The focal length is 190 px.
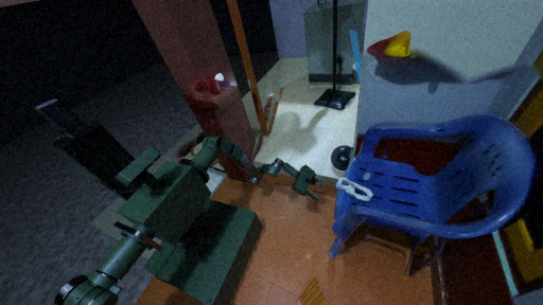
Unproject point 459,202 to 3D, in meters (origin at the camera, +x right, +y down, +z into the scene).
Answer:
(0.695, 0.186, 0.715)

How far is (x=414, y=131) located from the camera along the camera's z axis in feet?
3.011

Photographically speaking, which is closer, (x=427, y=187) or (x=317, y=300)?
(x=427, y=187)

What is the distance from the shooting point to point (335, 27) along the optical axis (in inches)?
67.55

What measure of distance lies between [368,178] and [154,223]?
0.987 metres

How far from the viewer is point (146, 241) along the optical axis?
685 millimetres

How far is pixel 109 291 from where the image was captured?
619 mm

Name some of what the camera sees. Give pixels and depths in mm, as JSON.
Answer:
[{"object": "blue plastic chair", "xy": [417, 205], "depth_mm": 883}]

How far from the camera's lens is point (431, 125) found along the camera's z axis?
89.2cm

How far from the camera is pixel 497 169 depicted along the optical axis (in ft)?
1.931

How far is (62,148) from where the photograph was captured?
0.634 m

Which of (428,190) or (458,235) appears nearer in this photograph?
(458,235)

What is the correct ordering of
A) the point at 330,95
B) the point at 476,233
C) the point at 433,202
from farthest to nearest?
1. the point at 330,95
2. the point at 433,202
3. the point at 476,233

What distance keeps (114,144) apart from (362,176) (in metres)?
1.162

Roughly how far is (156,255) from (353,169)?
4.142 ft

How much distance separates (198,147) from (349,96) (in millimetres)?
1697

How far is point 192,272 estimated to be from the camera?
1046 millimetres

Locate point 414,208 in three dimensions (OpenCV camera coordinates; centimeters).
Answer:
(64.7, 25.2, 87.8)
